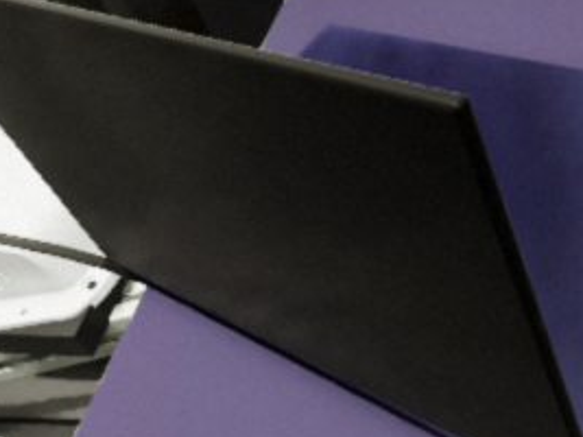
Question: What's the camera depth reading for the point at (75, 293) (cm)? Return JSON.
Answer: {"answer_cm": 70}

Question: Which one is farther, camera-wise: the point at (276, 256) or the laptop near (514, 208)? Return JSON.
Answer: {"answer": "laptop near (514, 208)"}

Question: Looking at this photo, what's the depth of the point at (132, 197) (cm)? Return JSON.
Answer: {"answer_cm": 48}

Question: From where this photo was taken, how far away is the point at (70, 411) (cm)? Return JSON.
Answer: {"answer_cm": 72}

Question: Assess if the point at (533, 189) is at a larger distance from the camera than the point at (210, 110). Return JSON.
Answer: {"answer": true}

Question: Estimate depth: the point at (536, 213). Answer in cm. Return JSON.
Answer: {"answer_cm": 50}

